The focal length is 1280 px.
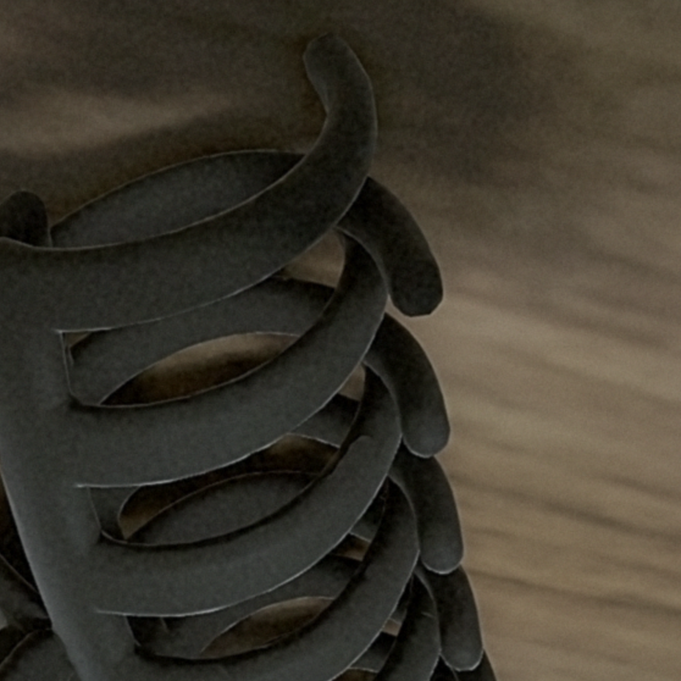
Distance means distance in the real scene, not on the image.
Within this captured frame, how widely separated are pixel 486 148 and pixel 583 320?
0.070ft

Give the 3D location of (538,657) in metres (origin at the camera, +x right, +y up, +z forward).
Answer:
(0.024, -0.038, 0.153)

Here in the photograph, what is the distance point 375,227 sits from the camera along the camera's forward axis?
0.298 feet

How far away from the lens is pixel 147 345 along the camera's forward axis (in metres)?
0.11

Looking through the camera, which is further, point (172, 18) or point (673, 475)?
point (673, 475)

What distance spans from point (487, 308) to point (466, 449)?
0.02m

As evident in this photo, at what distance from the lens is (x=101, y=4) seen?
102 millimetres

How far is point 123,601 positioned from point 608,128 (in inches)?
2.22

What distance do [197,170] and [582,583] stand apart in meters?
0.07

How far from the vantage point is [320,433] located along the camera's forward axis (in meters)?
0.12

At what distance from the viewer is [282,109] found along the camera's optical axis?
10.8 cm

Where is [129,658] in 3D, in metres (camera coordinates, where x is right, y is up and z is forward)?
(-0.017, -0.026, 0.104)

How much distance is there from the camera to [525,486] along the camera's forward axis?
136 millimetres

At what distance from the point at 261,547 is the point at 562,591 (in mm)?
61

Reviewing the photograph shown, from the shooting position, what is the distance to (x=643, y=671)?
15.6 centimetres

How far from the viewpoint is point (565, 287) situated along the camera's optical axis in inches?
4.77

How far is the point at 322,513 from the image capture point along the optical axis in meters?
0.10

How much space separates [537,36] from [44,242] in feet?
0.14

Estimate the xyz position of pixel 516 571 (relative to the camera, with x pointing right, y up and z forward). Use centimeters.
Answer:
(2.0, -2.6, 14.4)
